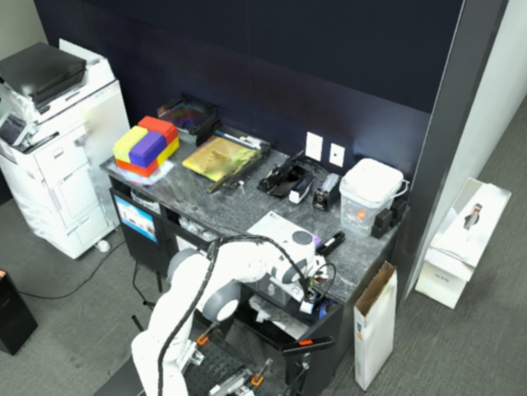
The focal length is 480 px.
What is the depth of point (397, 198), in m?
2.195
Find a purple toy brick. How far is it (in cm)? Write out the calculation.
Position in the image: (151, 151)
Edge pixels: (132, 164), (162, 134)
Span in the image = √((162 − 132)² + (164 − 134)²) = 42 px
Real span ≈ 21.0 cm
Depth = focal length × real span ÷ span in the image = 480 × 21.0 ÷ 42 = 240.0 cm
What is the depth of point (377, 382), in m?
2.484
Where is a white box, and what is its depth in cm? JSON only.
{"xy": [468, 246], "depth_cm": 256.2}
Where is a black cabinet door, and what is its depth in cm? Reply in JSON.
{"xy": [144, 232], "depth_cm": 268.0}
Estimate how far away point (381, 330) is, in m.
2.295
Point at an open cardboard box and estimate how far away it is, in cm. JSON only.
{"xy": [370, 360], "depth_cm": 232.2}
